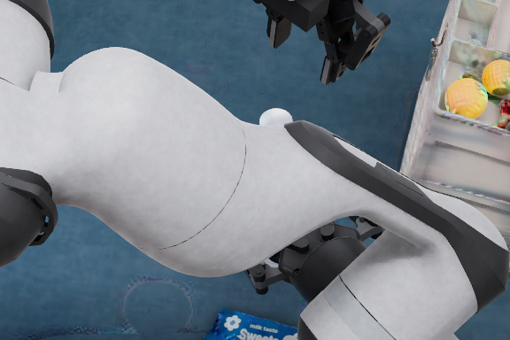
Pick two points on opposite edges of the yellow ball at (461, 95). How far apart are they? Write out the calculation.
Physical size ~ 3.9 cm
Edge pixels: (446, 91), (486, 103)
Apparent size = sqrt((486 - 446)**2 + (103 - 91)**2) = 42 px
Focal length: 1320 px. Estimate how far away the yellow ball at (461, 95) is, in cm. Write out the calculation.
Distance from the camera = focal length * physical size / apparent size = 1320 * 3.9 / 42 = 122.6 cm
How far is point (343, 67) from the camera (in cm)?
115.7
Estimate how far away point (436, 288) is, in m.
1.006
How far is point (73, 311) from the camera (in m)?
1.386
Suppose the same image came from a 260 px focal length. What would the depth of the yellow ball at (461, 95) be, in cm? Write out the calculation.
Distance from the camera = focal length * physical size / apparent size = 260 * 3.9 / 42 = 24.1 cm
